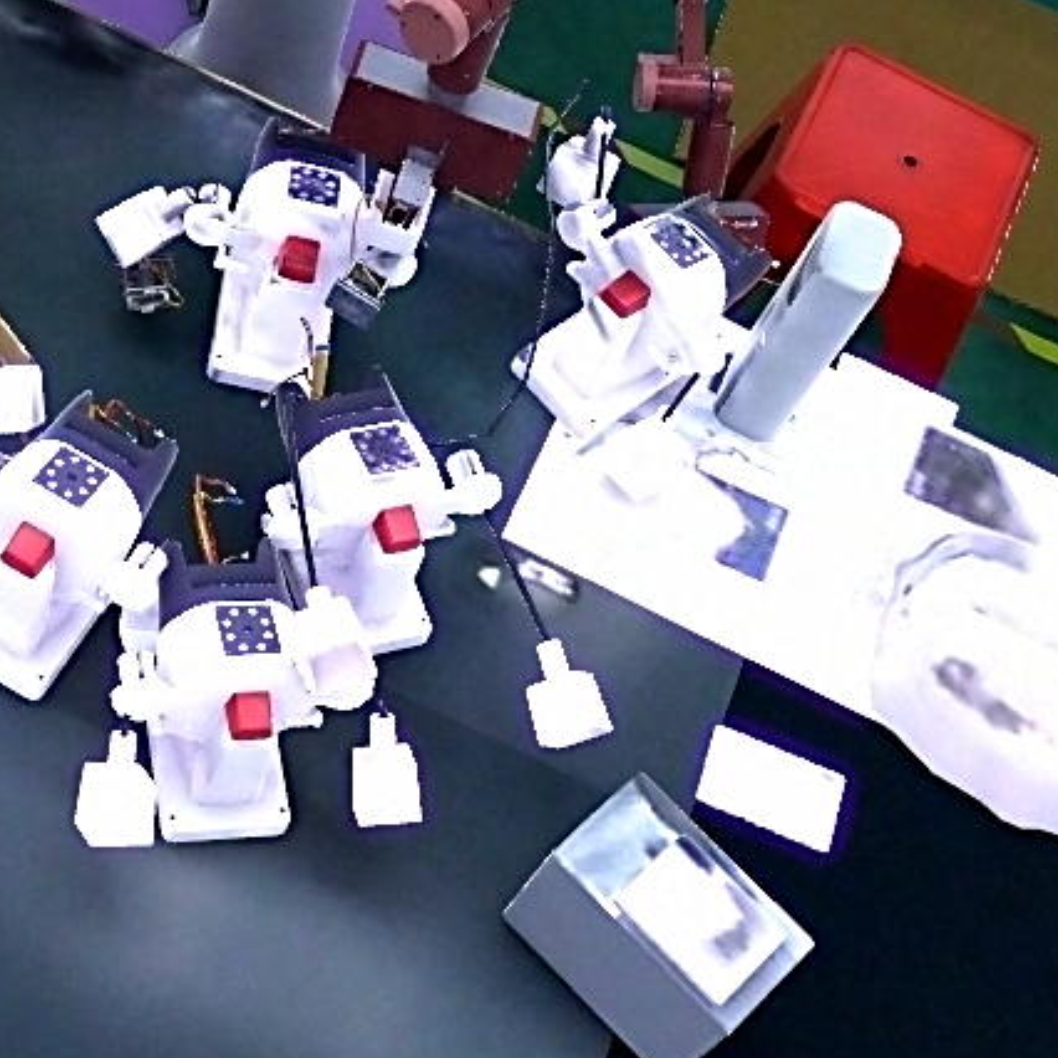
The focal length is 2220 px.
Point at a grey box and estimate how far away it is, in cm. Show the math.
Location: (627, 865)
Opposite edges: (566, 839), (744, 1018)
Apparent size = √((744 - 566)² + (1018 - 839)²) = 252 px
Actual size ≈ 19.3 cm
Depth = focal length × actual size / apparent size = 2220 × 19.3 / 252 = 170.0 cm
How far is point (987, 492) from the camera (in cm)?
219.9
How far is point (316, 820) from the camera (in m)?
1.881
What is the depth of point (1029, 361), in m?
3.320
